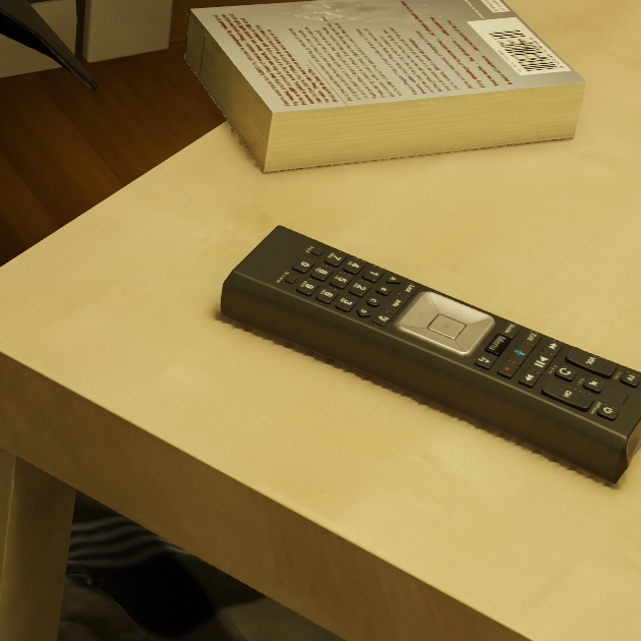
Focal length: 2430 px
The depth of the thick paperback book at (x=272, y=59) is 117.1 cm.
Of the spot at pixel (x=245, y=28) and the black remote control at (x=525, y=400), the one with the larger depth is the spot at pixel (x=245, y=28).
The spot at pixel (x=469, y=242) appears at a camera distance of 112.6 cm.
